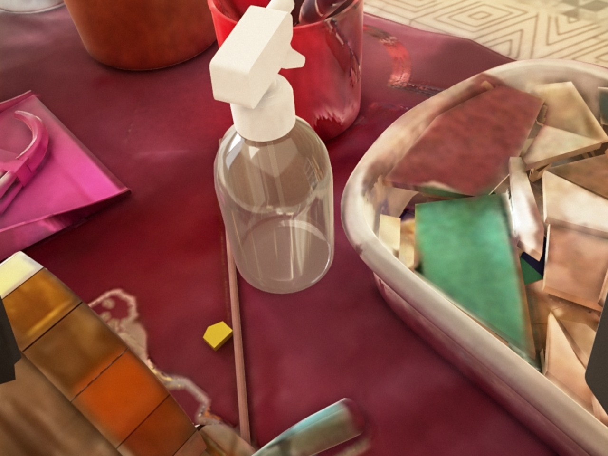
Question: Along the line the hand is pointing, how far ahead of the fingertips does the clear spray bottle at 278,216 lie? Measure in m.
Answer: 0.181m

Question: Along the line the hand is pointing, how far ahead of the fingertips does the point at 17,433 lie? Measure in m.
Answer: 0.073m

Question: Along the line the hand is pointing, how far ahead of the fingertips does the point at 62,141 lie? Measure in m.
Answer: 0.333m

Question: Along the line the hand is pointing, how far ahead of the fingertips does the point at 430,261 lie? Measure in m.
Answer: 0.187m

Question: Say the move that gets the fingers lined up with the point at 17,433. Measure in m.
Answer: left: 0.088m; down: 0.095m

